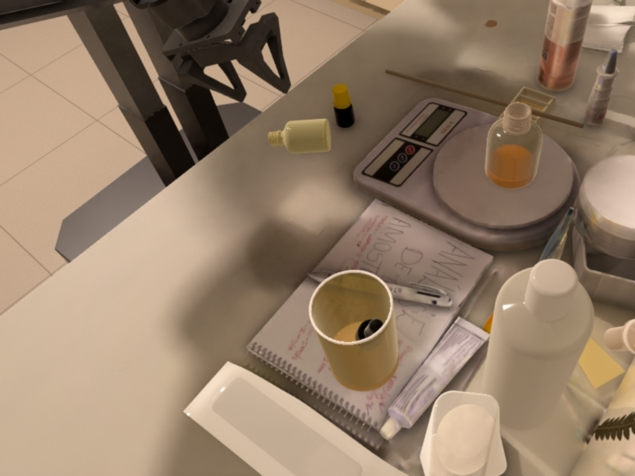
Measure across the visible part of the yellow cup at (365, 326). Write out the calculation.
True span ≈ 6.4 cm
Opposite edges: (320, 345), (394, 315)
Span in pixels = √((394 - 320)² + (345 - 315)²) = 80 px
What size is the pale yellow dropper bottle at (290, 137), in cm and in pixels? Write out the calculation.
True span ≈ 7.6 cm
Opposite edges: (268, 139), (330, 134)
Span in pixels = √((330 - 268)² + (139 - 134)²) = 62 px
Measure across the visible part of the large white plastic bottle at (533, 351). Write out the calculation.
True span ≈ 6.1 cm
Opposite edges: (489, 337), (576, 365)
Span in pixels = √((576 - 489)² + (365 - 337)²) = 91 px
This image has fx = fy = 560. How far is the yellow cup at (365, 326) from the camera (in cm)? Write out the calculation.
Depth = focal length · true span / span in pixels = 560 · 6.4 / 80 = 44.8 cm
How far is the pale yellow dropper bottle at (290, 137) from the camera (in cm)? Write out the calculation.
Depth = focal length · true span / span in pixels = 560 · 7.6 / 62 = 68.6 cm
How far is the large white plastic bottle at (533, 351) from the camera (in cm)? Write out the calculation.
Depth = focal length · true span / span in pixels = 560 · 6.1 / 91 = 37.5 cm
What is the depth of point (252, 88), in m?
1.974
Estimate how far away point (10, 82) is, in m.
2.116
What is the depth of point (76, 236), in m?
1.314
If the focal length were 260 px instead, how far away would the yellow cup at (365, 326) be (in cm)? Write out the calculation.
Depth = focal length · true span / span in pixels = 260 · 6.4 / 80 = 20.8 cm
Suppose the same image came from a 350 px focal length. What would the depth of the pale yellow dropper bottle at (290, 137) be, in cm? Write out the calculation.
Depth = focal length · true span / span in pixels = 350 · 7.6 / 62 = 42.9 cm
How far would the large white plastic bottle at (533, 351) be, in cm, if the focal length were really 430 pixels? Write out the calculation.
Depth = focal length · true span / span in pixels = 430 · 6.1 / 91 = 28.8 cm
